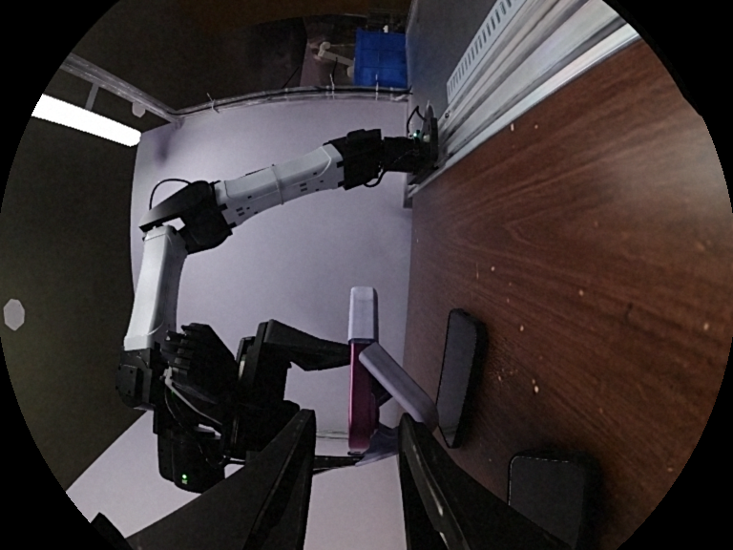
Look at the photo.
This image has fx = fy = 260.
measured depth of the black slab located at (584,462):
0.063 m
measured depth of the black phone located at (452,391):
0.244 m
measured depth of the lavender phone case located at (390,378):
0.084 m
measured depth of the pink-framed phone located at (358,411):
0.079 m
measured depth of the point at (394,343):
0.691 m
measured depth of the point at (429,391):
0.366 m
